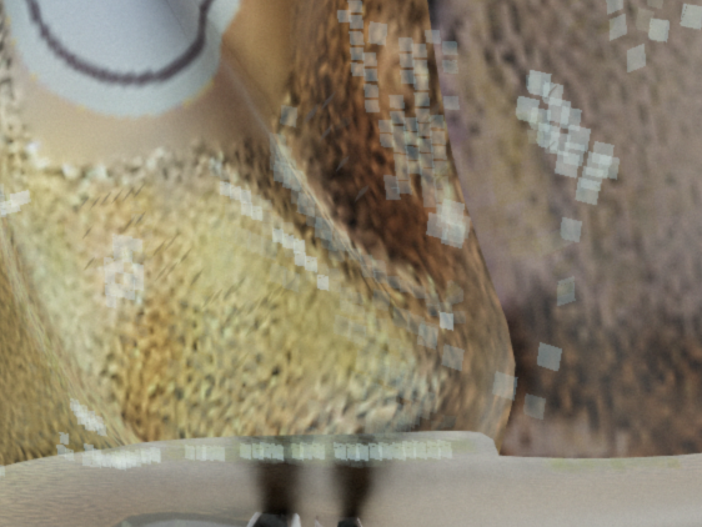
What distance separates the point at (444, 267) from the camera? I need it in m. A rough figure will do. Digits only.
0.06

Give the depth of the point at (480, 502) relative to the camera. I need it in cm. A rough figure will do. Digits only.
9

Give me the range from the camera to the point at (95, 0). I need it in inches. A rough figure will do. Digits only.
3

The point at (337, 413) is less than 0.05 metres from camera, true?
No

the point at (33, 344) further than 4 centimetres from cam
Yes

